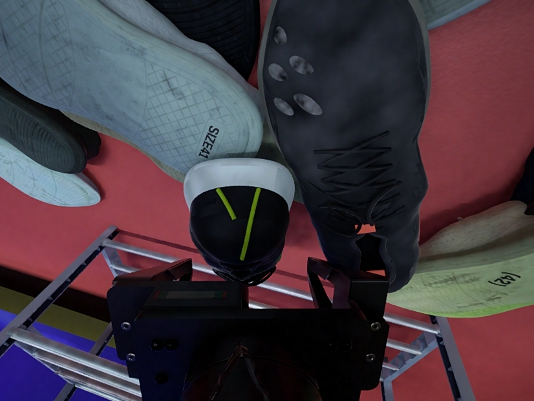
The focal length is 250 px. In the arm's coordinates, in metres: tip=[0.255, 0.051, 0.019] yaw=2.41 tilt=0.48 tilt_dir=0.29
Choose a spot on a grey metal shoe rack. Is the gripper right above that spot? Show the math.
Grey metal shoe rack: at (77, 365)
Spot straight below the gripper: (251, 263)
Gap right in the picture ≈ -0.233 m
Gap up in the picture ≈ -0.218 m
Picture right, in the arm's axes = (cos(yaw), sin(yaw)) = (cos(2.41), sin(2.41)) = (-0.744, 0.668)
Picture up, in the arm's axes = (-sin(yaw), cos(yaw)) = (-0.668, -0.744)
Move = gap right * picture right + gap up * picture up = -0.233 * (-0.744, 0.668) + (-0.218) * (-0.668, -0.744) = (0.319, 0.007) m
New position = tip + move = (0.255, 0.051) + (0.319, 0.007) = (0.574, 0.058) m
Length of the move = sqrt(0.319^2 + 0.007^2) = 0.319 m
Lined up (within 0.02 m)? 0.319 >= 0.02, so no
